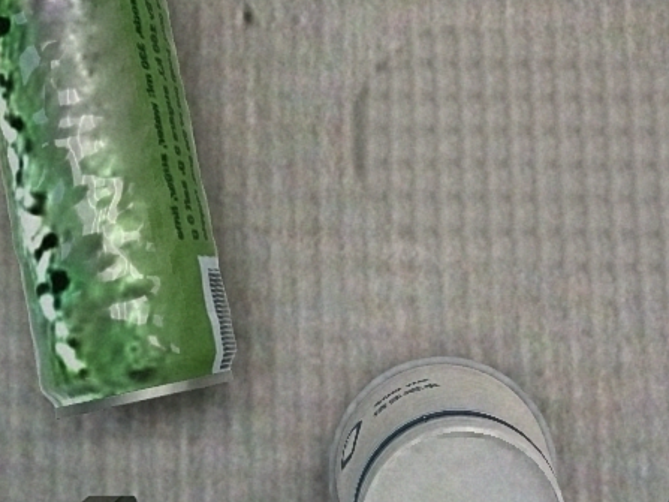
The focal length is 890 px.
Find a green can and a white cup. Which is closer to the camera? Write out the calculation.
Green can: pixel (77, 176), depth ~ 24.3 cm
White cup: pixel (412, 498), depth ~ 21.5 cm
Comparison: 21.5 < 24.3
Answer: white cup
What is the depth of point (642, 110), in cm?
30.0
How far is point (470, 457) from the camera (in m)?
0.216
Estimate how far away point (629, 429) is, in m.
0.291
